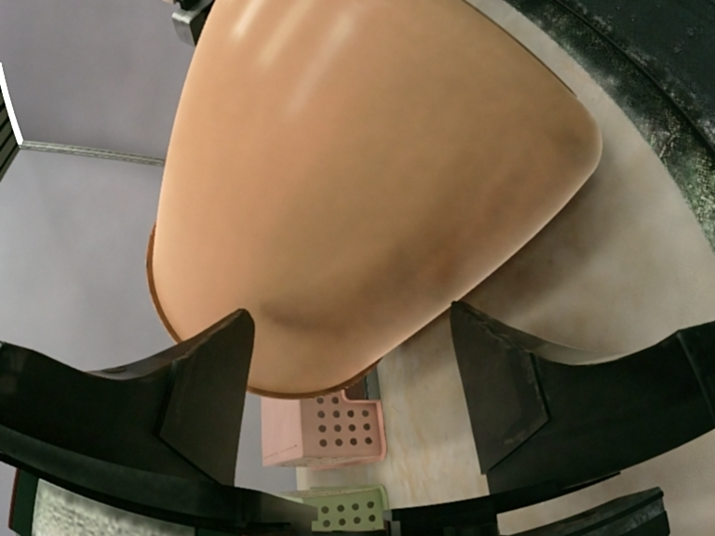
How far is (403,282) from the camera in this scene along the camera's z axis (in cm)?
13.0

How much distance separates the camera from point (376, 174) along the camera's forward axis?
94 millimetres

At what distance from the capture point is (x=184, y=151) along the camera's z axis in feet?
0.417

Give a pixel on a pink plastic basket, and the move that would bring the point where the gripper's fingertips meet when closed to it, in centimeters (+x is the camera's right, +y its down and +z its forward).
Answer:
(290, 437), offset (-6.9, 16.8, 19.8)

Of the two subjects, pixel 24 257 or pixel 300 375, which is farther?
pixel 24 257

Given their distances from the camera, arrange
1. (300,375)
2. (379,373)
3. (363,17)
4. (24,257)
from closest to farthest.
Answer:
(363,17) < (300,375) < (379,373) < (24,257)

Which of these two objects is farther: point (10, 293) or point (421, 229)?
point (10, 293)

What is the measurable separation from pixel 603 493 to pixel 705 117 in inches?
7.37

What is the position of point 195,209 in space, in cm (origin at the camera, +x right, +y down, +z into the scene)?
(-6.9, -2.5, 13.5)

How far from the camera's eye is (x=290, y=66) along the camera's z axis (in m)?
0.082

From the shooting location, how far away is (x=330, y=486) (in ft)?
1.424

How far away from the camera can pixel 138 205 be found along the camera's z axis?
0.753 meters

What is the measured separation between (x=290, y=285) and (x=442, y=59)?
9.8 cm

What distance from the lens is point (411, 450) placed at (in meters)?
0.276

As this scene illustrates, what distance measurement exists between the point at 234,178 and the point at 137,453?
0.090 meters

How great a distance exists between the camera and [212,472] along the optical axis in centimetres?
8.8

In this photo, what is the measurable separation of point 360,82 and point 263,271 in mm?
83

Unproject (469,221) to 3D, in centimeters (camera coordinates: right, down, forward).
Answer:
(3.6, -1.5, 10.6)
